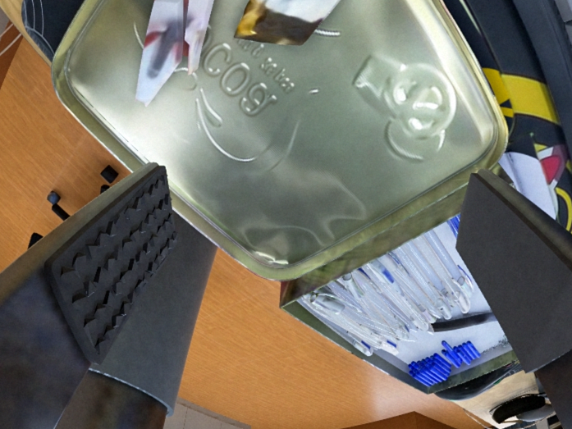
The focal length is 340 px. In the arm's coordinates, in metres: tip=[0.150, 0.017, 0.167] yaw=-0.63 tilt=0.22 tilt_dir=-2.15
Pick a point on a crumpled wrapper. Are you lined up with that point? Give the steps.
Crumpled wrapper: at (292, 1)
Spot straight below the gripper: (318, 77)
Gap right in the picture ~ -0.014 m
Gap up in the picture ~ 0.047 m
Picture right, in the arm's axes = (cos(yaw), sin(yaw)) = (cos(-0.63), sin(-0.63)) = (0.808, -0.589)
Picture up, in the arm's axes = (-sin(yaw), cos(yaw)) = (0.589, 0.808)
Move = gap right * picture right + gap up * picture up = -0.014 * (0.808, -0.589) + 0.047 * (0.589, 0.808) = (0.016, 0.046) m
Goal = tip + move = (0.150, 0.017) + (0.016, 0.046) = (0.166, 0.063) m
Length of the move = sqrt(0.016**2 + 0.046**2) = 0.049 m
Lined up (within 0.02 m)? 0.049 >= 0.02, so no
